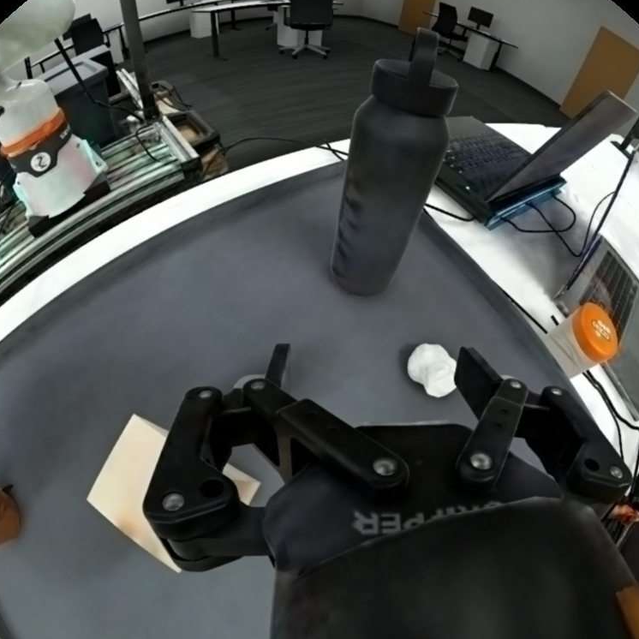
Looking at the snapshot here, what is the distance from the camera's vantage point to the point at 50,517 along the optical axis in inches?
8.11

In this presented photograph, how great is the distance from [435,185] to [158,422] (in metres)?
0.54

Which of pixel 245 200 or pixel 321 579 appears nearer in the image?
pixel 321 579

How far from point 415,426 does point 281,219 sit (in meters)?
0.37

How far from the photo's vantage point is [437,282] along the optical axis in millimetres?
382

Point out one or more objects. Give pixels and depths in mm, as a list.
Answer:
- silver laptop (598, 260): 452 mm
- black laptop (500, 174): 504 mm
- jar (568, 360): 302 mm
- black flask (373, 239): 279 mm

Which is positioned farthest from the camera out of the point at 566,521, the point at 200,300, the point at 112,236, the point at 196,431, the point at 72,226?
the point at 72,226

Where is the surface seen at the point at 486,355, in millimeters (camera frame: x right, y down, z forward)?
(196, 37, 338)

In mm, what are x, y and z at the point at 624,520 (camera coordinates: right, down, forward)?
(348, 209, 187)

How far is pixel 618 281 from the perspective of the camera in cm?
43.5

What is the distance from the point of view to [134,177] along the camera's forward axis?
48.2 cm

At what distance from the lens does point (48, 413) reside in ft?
0.86

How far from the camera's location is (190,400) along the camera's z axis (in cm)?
9.9

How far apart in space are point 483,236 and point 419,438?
0.46 m

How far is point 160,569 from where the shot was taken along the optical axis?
0.20m

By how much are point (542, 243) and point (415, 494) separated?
572mm

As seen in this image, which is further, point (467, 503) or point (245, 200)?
point (245, 200)

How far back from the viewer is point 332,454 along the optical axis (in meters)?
0.07
